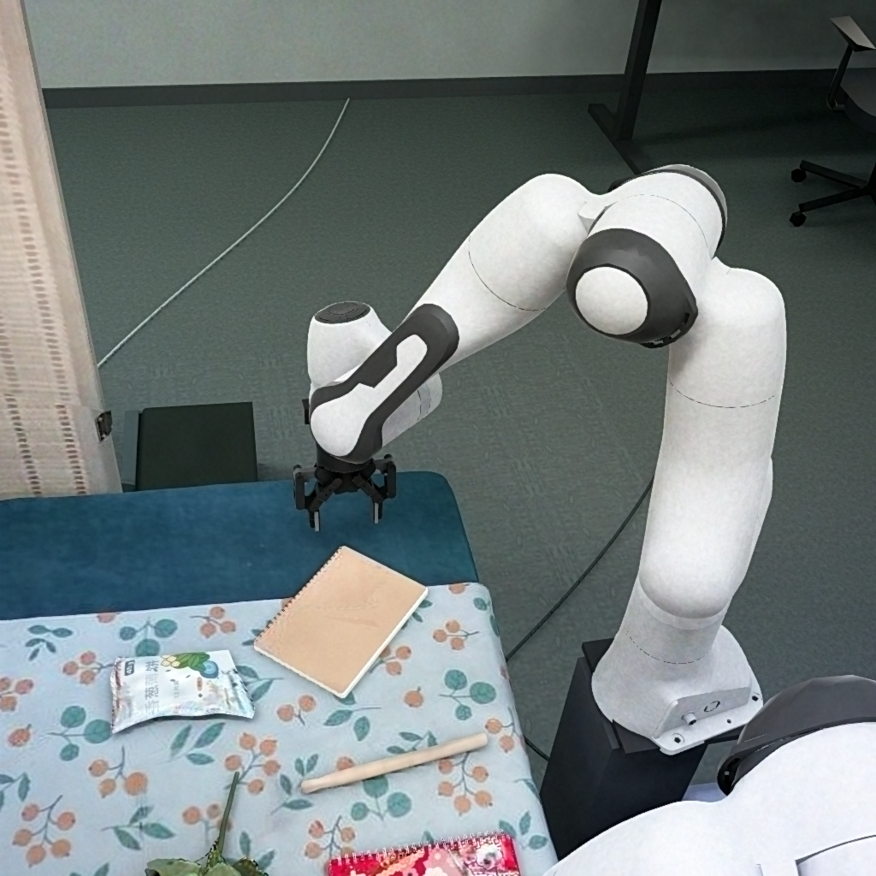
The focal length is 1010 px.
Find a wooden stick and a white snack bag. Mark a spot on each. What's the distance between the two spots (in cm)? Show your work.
Wooden stick: pixel (462, 747), depth ≈ 124.9 cm
White snack bag: pixel (203, 677), depth ≈ 127.3 cm
Difference across the image ≈ 33.4 cm
Depth difference = 127.3 − 124.9 = 2.4 cm
Distance = √(difference across the image² + depth difference²) = √(33.4² + 2.4²) = 33.5 cm
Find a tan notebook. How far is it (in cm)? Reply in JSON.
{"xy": [308, 635], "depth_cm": 135.8}
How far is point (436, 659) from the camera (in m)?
1.359
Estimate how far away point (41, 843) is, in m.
1.137
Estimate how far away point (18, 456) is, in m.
1.514
